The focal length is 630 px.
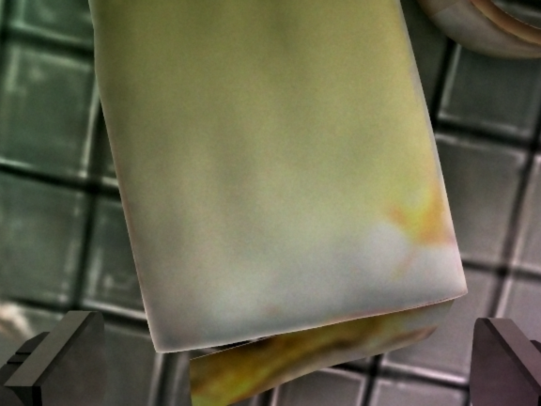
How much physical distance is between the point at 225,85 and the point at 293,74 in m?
0.02

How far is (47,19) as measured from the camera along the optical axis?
0.732 feet

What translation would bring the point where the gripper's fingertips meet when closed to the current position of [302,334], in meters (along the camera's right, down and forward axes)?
(0.007, 0.011, 0.064)

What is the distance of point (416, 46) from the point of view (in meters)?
0.22

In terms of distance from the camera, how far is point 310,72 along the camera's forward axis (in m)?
0.18

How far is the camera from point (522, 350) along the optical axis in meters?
0.12

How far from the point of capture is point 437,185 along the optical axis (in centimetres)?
19.2

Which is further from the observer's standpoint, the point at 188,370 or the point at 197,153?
the point at 188,370

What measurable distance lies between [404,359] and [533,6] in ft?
0.45

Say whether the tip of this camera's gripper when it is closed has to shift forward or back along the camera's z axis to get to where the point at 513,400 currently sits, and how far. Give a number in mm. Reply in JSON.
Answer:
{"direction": "back", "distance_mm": 34}

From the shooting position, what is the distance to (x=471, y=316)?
0.784 feet

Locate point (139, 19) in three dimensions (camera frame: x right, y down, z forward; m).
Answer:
(-0.037, -0.052, 0.179)

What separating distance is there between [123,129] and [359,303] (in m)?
0.09

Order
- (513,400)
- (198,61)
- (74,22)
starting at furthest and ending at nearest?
(74,22) → (198,61) → (513,400)

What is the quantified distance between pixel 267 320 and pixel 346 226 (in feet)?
0.13

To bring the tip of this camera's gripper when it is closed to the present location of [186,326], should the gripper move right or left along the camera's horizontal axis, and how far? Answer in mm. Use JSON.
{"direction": "left", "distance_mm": 30}

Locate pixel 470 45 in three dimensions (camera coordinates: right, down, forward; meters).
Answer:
(0.069, -0.054, 0.216)

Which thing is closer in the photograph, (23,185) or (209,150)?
(209,150)

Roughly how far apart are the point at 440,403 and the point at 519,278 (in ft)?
0.19

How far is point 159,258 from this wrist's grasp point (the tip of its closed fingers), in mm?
58

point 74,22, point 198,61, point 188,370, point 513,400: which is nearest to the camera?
point 513,400

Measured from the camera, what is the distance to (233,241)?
0.19m

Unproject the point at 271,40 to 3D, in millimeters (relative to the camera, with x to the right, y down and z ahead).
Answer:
(0, -46, 179)

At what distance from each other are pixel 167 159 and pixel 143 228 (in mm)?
23

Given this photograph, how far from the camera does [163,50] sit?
180 millimetres

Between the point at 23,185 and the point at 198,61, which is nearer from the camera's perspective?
the point at 198,61

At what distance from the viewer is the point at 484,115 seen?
0.743 ft
